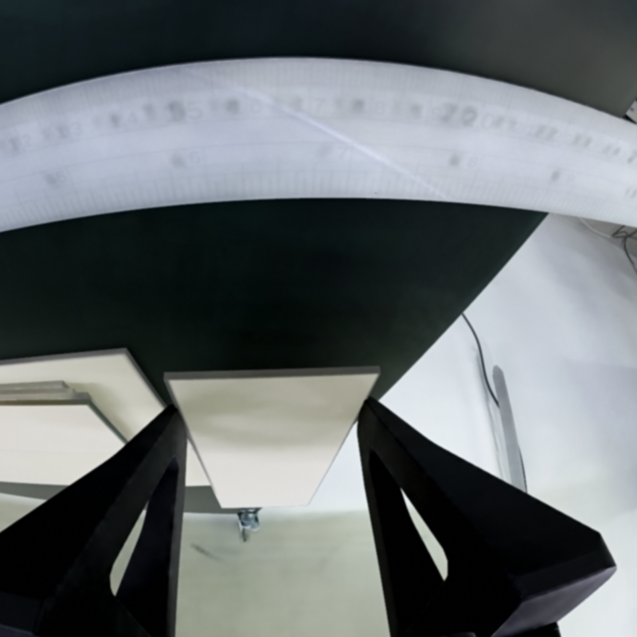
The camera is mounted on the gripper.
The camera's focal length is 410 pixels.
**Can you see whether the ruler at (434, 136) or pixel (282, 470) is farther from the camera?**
pixel (282, 470)

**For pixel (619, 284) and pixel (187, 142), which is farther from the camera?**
pixel (619, 284)

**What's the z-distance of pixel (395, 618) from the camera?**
3.1in

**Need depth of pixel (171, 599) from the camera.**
3.1in

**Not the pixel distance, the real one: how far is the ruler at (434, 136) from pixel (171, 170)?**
1.9in

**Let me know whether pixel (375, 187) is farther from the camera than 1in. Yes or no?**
yes

